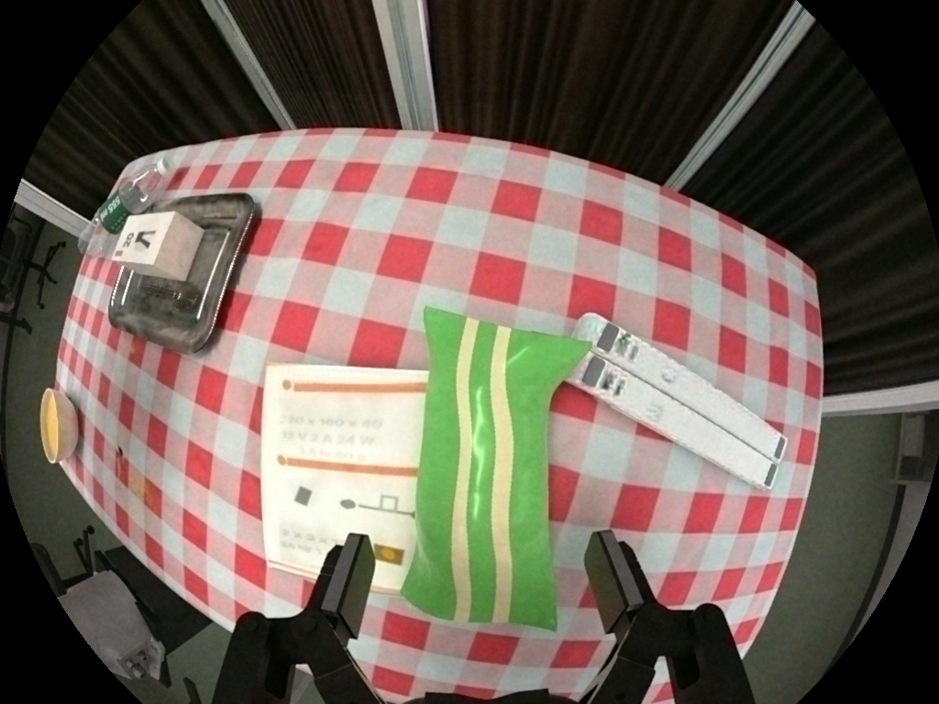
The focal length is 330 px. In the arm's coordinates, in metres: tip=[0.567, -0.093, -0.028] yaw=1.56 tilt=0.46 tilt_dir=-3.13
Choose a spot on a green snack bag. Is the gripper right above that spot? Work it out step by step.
Green snack bag: at (469, 469)
Where the gripper would land: (479, 512)
Gap right in the picture ≈ -0.004 m
Gap up in the picture ≈ 0.022 m
Picture right, in the arm's axes = (cos(yaw), sin(yaw)) = (cos(1.56), sin(1.56)) = (0.011, 1.000)
Picture up, in the arm's axes = (-sin(yaw), cos(yaw)) = (-1.000, 0.011)
Move = gap right * picture right + gap up * picture up = -0.004 * (0.011, 1.000) + 0.022 * (-1.000, 0.011) = (-0.022, -0.004) m
Target = tip + move = (0.567, -0.093) + (-0.022, -0.004) = (0.545, -0.097) m
Distance to move = sqrt((-0.022)^2 + (-0.004)^2) = 0.022 m
Lined up (within 0.02 m)? 0.022 >= 0.02, so no
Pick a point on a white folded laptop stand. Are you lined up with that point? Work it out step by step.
White folded laptop stand: at (644, 387)
Where the gripper would land: (479, 512)
Gap right in the picture ≈ 0.128 m
Gap up in the picture ≈ 0.064 m
Picture right, in the arm's axes = (cos(yaw), sin(yaw)) = (cos(1.56), sin(1.56)) = (0.011, 1.000)
Picture up, in the arm's axes = (-sin(yaw), cos(yaw)) = (-1.000, 0.011)
Move = gap right * picture right + gap up * picture up = 0.128 * (0.011, 1.000) + 0.064 * (-1.000, 0.011) = (-0.063, 0.129) m
Target = tip + move = (0.567, -0.093) + (-0.063, 0.129) = (0.504, 0.036) m
Distance to move = sqrt((-0.063)^2 + 0.129^2) = 0.144 m
Lined up (within 0.02 m)? 0.144 >= 0.02, so no
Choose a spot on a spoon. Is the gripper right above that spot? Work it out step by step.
Spoon: at (185, 296)
Where the gripper would land: (479, 512)
Gap right in the picture ≈ -0.314 m
Gap up in the picture ≈ 0.157 m
Picture right, in the arm's axes = (cos(yaw), sin(yaw)) = (cos(1.56), sin(1.56)) = (0.011, 1.000)
Picture up, in the arm's axes = (-sin(yaw), cos(yaw)) = (-1.000, 0.011)
Move = gap right * picture right + gap up * picture up = -0.314 * (0.011, 1.000) + 0.157 * (-1.000, 0.011) = (-0.160, -0.312) m
Target = tip + move = (0.567, -0.093) + (-0.160, -0.312) = (0.407, -0.405) m
Distance to move = sqrt((-0.160)^2 + (-0.312)^2) = 0.351 m
Lined up (within 0.02 m)? 0.351 >= 0.02, so no
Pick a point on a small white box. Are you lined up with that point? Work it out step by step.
Small white box: at (169, 258)
Where the gripper would land: (479, 512)
Gap right in the picture ≈ -0.318 m
Gap up in the picture ≈ 0.189 m
Picture right, in the arm's axes = (cos(yaw), sin(yaw)) = (cos(1.56), sin(1.56)) = (0.011, 1.000)
Picture up, in the arm's axes = (-sin(yaw), cos(yaw)) = (-1.000, 0.011)
Move = gap right * picture right + gap up * picture up = -0.318 * (0.011, 1.000) + 0.189 * (-1.000, 0.011) = (-0.192, -0.316) m
Target = tip + move = (0.567, -0.093) + (-0.192, -0.316) = (0.375, -0.409) m
Distance to move = sqrt((-0.192)^2 + (-0.316)^2) = 0.370 m
Lined up (within 0.02 m)? 0.370 >= 0.02, so no
